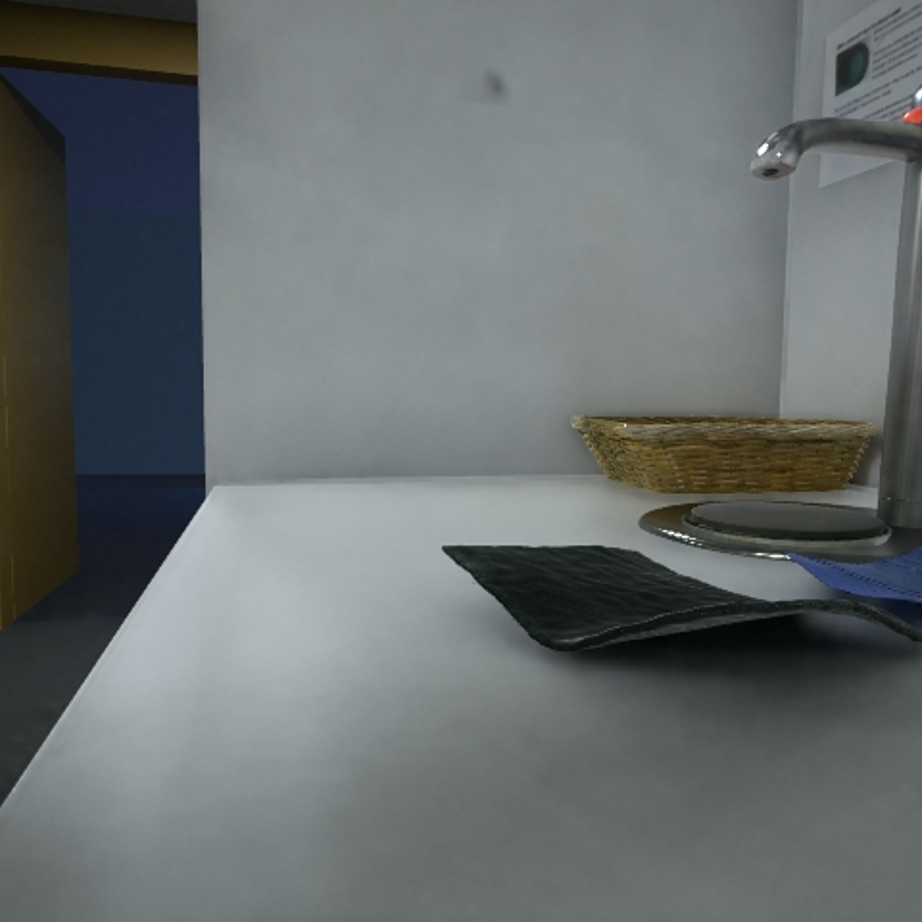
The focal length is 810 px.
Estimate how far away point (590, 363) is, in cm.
80.6
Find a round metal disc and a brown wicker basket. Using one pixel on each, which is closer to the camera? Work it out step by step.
Round metal disc: pixel (824, 527), depth ≈ 47.3 cm
Brown wicker basket: pixel (807, 446), depth ≈ 70.2 cm
Depths: 47.3 < 70.2
Closer to the camera: round metal disc
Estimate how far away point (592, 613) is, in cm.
30.2
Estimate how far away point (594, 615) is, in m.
0.301
